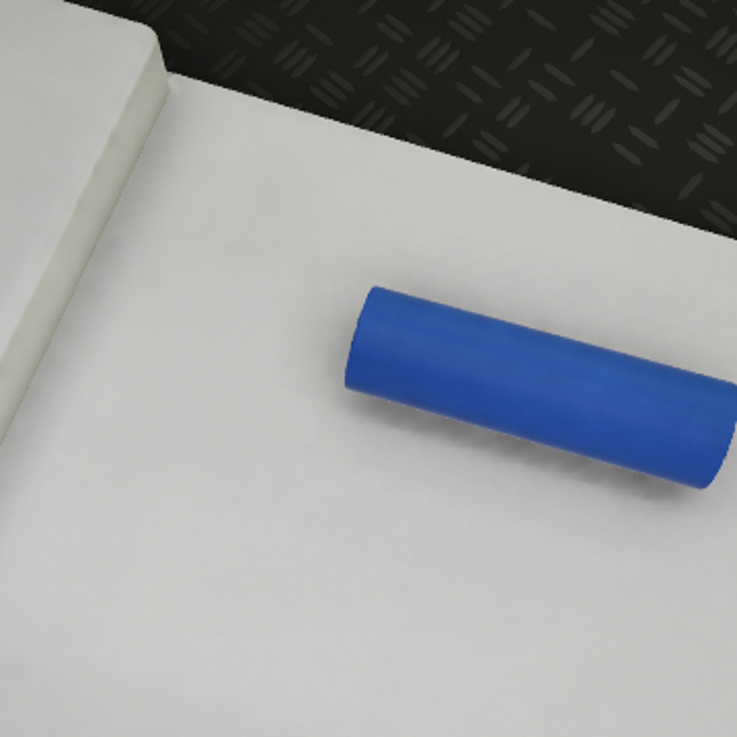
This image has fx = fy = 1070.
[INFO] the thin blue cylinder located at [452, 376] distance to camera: 0.140 m
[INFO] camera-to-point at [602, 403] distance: 0.138 m
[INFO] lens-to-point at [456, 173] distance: 0.167 m
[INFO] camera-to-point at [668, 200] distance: 0.173 m
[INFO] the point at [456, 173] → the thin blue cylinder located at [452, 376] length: 0.041 m
